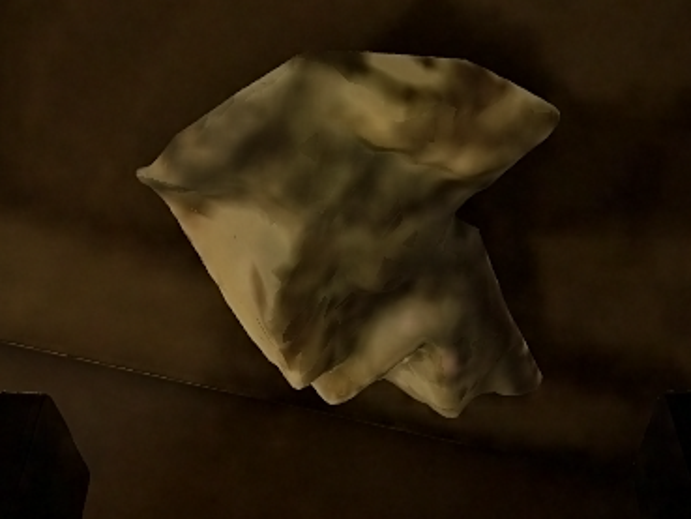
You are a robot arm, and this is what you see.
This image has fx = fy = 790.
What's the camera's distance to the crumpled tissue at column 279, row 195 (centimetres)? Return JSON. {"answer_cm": 11.8}
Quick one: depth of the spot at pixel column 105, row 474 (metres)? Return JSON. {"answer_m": 0.166}
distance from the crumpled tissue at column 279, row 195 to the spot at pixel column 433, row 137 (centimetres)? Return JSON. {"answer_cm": 2.5}
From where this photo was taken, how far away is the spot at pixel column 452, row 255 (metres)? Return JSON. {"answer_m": 0.145}
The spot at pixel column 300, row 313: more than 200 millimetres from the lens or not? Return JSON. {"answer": false}
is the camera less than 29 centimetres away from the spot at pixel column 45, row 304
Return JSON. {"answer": true}
